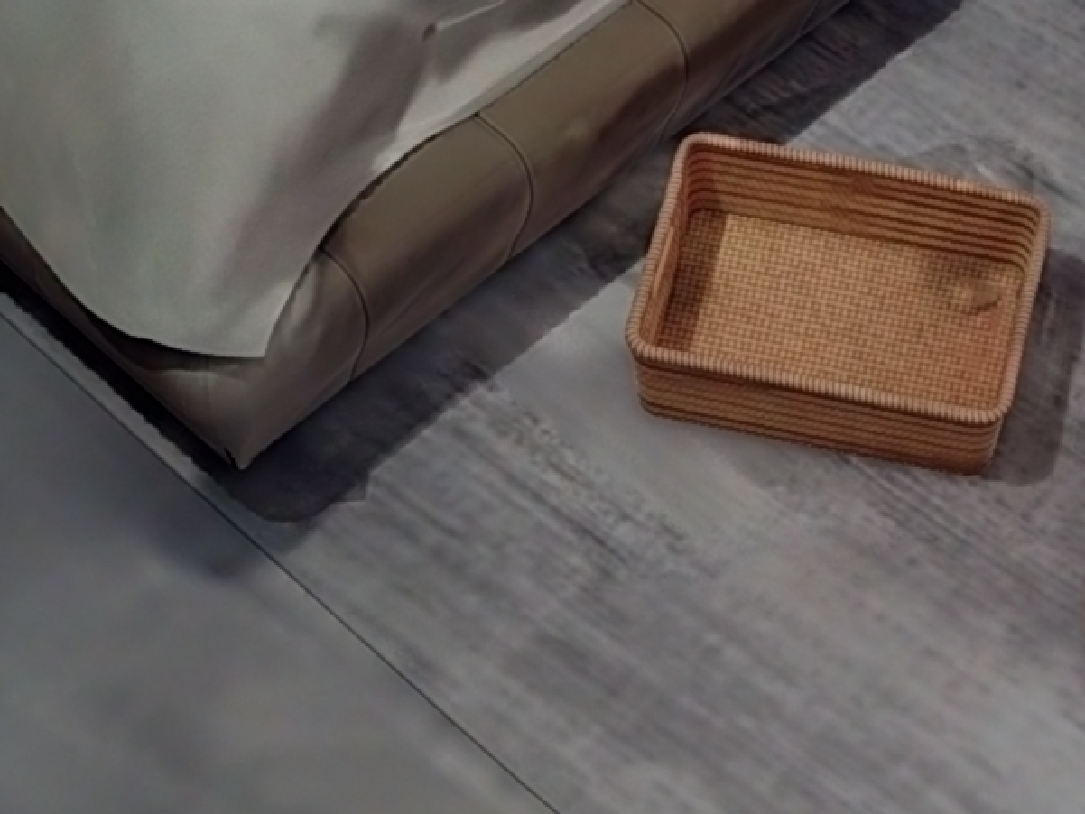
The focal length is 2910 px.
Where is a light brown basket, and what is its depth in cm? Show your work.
Pixel: (948, 275)
Edge pixels: (644, 264), (1025, 341)
Span in the image = sqrt((1025 - 644)^2 + (341 - 264)^2) = 389 px
Actual span: about 39.8 cm
Distance = focal length * actual span / span in the image = 2910 * 39.8 / 389 = 297.7 cm
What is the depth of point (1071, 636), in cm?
291.7
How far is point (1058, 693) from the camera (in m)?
2.884
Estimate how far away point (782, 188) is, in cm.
311.8
